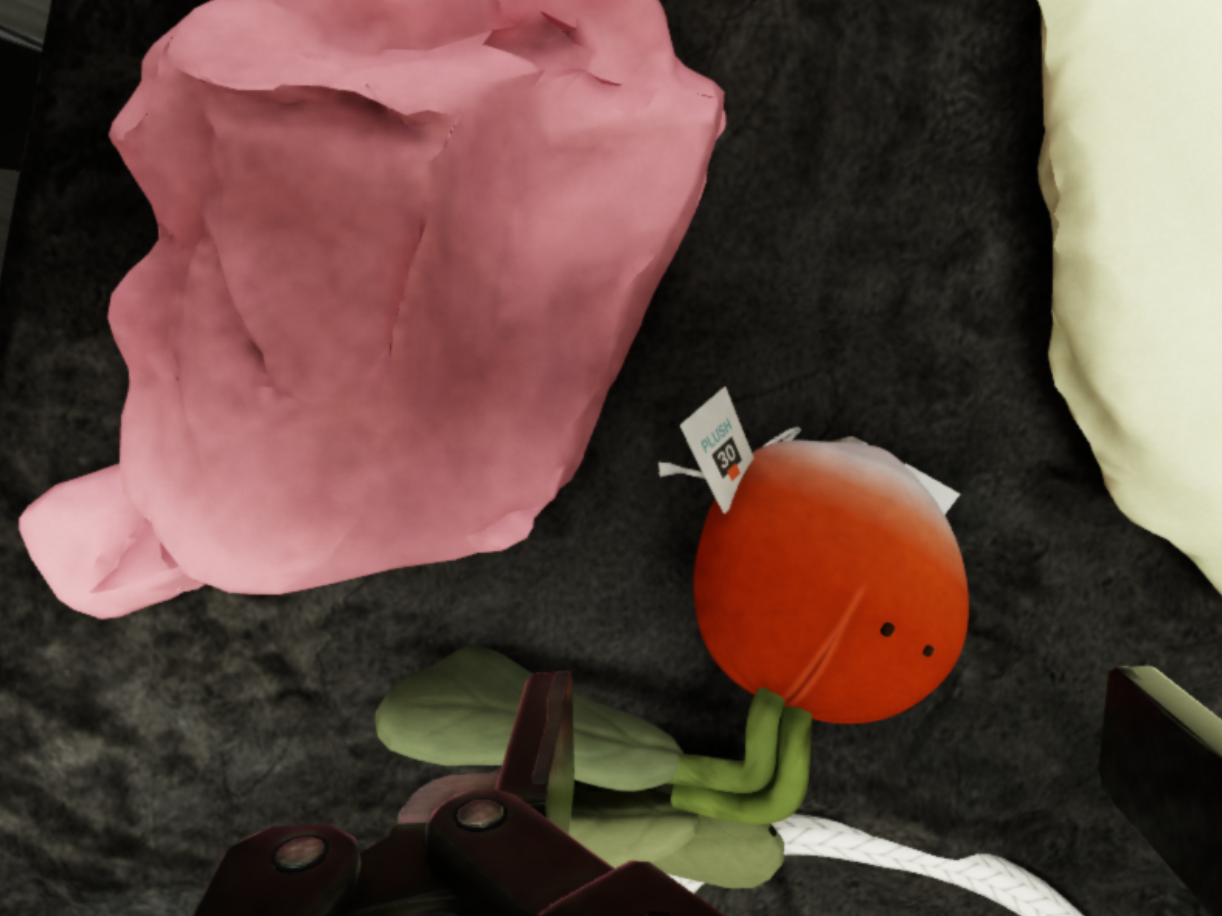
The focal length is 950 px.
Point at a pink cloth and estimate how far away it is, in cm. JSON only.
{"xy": [510, 233], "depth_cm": 22.4}
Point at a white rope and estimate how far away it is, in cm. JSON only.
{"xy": [991, 877], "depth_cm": 30.7}
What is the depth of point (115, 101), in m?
0.266
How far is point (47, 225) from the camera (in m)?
0.272
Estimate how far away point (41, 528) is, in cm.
26.1
